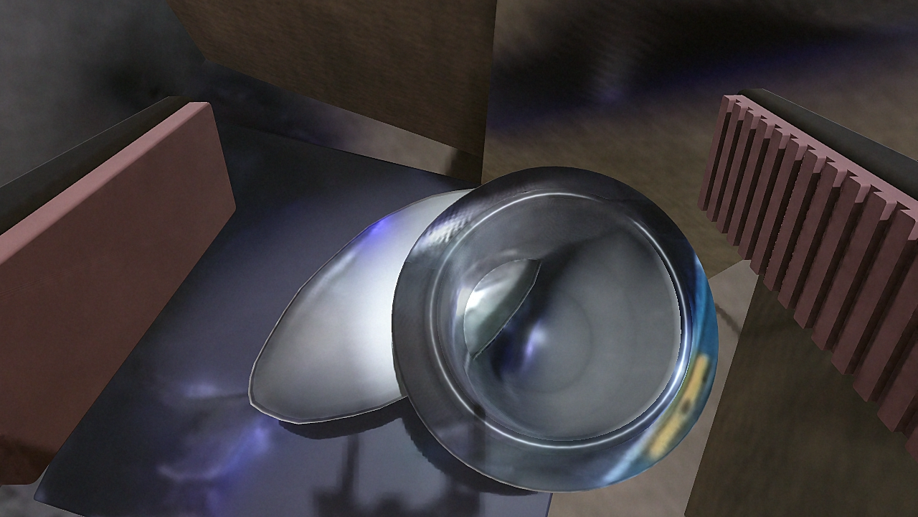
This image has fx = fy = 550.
EE-frame vertical error the spot at pixel (447,225) ... Down: 18.4 cm.
shift to point the gripper at the spot at pixel (475,408) ... Right: 1.4 cm and down: 27.3 cm.
end effector centering move for the spot at pixel (274,408) ... Left: 15.5 cm and down: 32.1 cm.
fingertip-to-spot at pixel (447,225) lateral offset ... Left: 0.7 cm.
